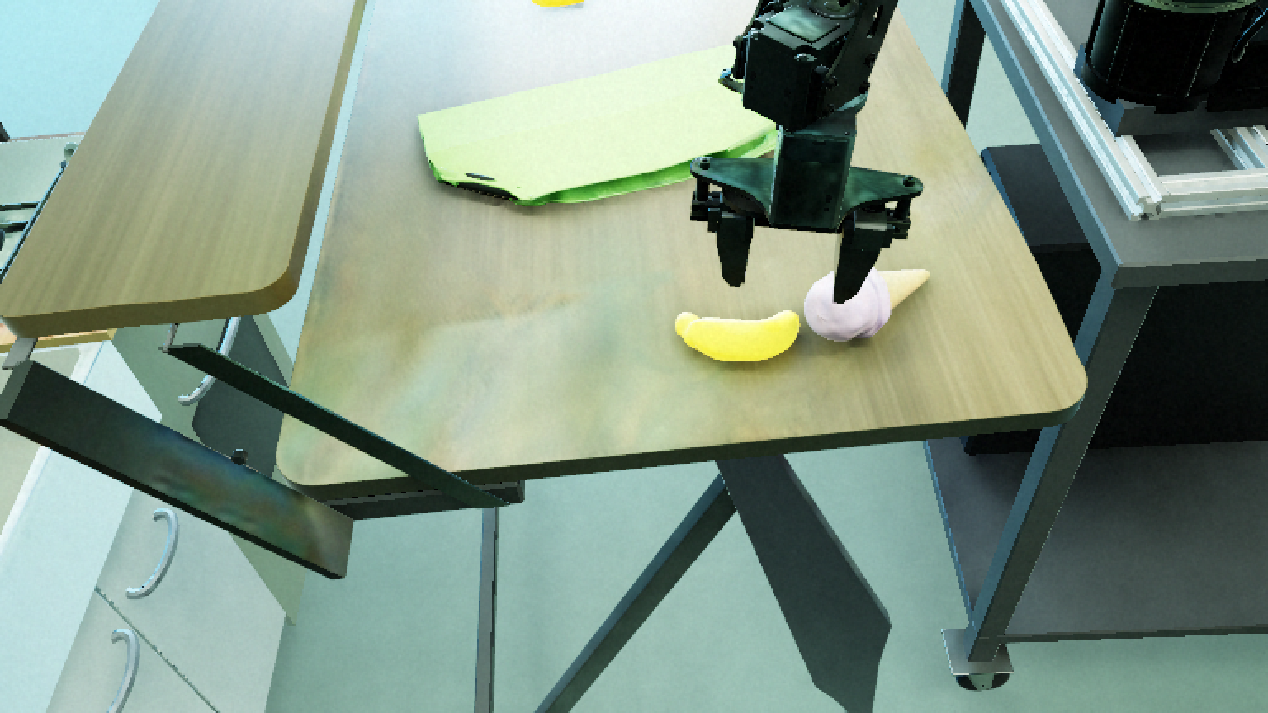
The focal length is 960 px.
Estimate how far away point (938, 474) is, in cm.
114.7
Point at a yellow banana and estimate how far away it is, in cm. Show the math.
Pixel: (704, 335)
Edges: (682, 337), (797, 335)
Apparent size = sqrt((797 - 682)^2 + (337 - 335)^2) = 115 px
Physical size ≈ 6.3 cm
Distance from the camera = focal length * physical size / apparent size = 960 * 6.3 / 115 = 52.6 cm
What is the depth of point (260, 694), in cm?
110.7
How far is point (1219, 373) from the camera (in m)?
1.050
